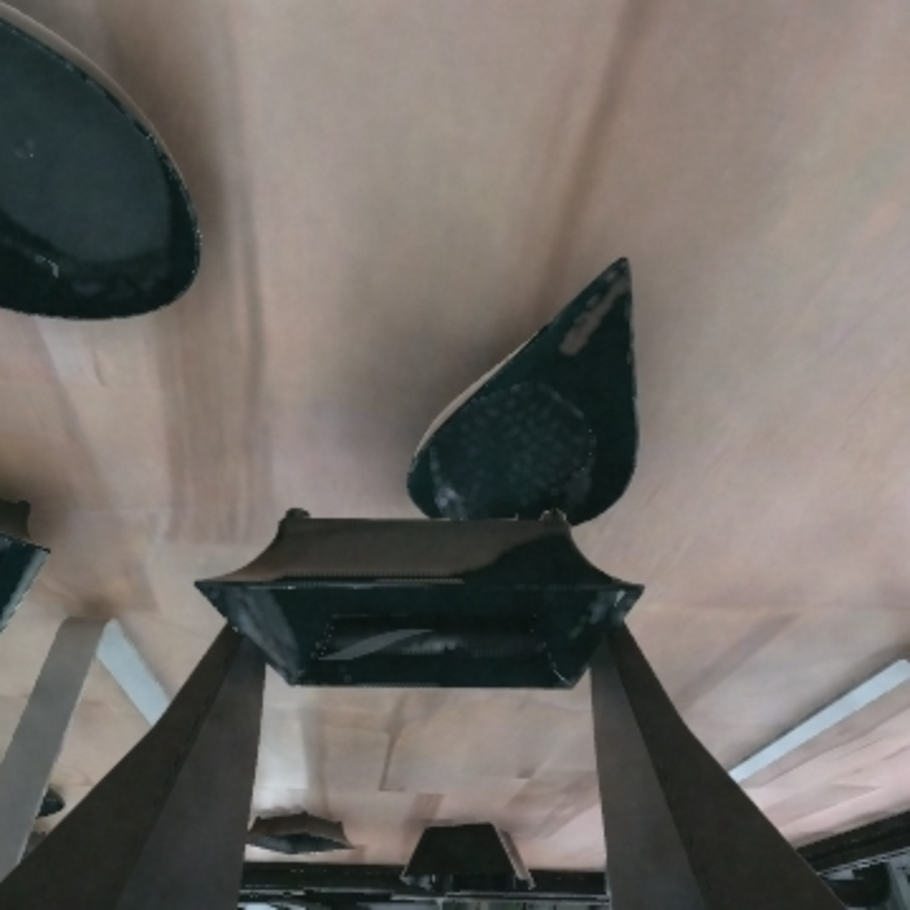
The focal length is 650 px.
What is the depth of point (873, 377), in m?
0.139
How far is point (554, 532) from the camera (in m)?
0.100
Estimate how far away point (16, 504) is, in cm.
17.0
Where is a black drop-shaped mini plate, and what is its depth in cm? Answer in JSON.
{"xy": [544, 446], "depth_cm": 15.3}
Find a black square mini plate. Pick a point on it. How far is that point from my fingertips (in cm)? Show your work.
Where the fingertips would meet: at (431, 622), depth ≈ 11.8 cm
Black square mini plate: at (380, 580), depth ≈ 8.9 cm
Ahead = object depth - fingertip depth = 8.9 - 11.8 = -2.9 cm
Right of the fingertips ≈ -0.6 cm
Down from the fingertips ≈ -1.3 cm
Straight-line distance = √(ahead² + right² + down²) = √((-2.9)² + (-0.6)² + (-1.3)²) = 3.2 cm
